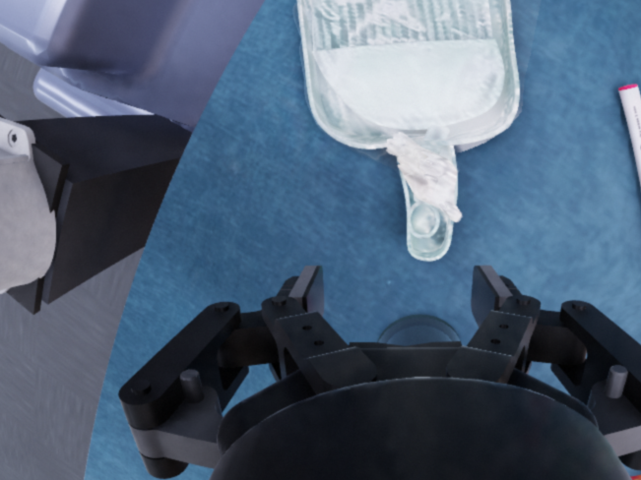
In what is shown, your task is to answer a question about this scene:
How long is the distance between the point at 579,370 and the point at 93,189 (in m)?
0.422

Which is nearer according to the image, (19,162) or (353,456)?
(353,456)

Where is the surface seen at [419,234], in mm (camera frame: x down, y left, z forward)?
(-3, -64, 272)

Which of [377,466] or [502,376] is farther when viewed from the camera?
[502,376]

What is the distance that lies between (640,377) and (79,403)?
182.4 centimetres

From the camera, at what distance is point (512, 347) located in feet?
0.307

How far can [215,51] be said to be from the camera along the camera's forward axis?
1.677ft

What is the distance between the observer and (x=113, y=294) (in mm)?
1263

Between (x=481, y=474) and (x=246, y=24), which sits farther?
(x=246, y=24)

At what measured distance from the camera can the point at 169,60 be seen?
1.606ft

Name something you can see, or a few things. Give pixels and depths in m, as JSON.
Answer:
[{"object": "light green dustpan", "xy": [427, 91], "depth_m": 0.255}]

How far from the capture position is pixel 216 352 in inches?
4.72

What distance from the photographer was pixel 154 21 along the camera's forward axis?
430mm

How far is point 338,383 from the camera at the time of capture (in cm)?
8.3

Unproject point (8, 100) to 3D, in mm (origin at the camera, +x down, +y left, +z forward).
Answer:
(-452, 1080, 1154)

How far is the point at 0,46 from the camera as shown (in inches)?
43.69

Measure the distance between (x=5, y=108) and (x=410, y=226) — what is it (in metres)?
1.518

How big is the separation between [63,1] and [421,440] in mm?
420
